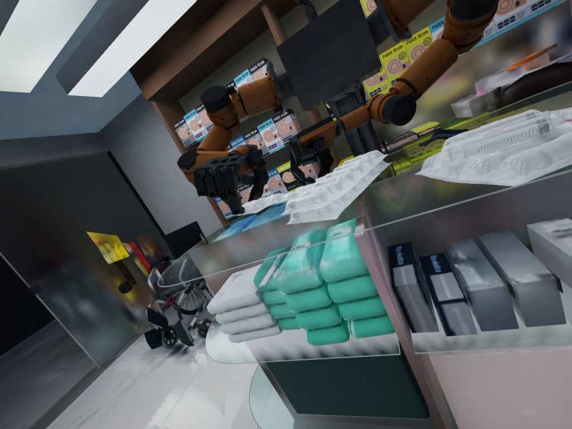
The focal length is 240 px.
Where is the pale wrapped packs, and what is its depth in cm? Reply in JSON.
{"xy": [249, 308], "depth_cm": 56.8}
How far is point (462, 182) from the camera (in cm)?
33.2
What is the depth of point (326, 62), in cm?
92.7
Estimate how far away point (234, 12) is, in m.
1.732
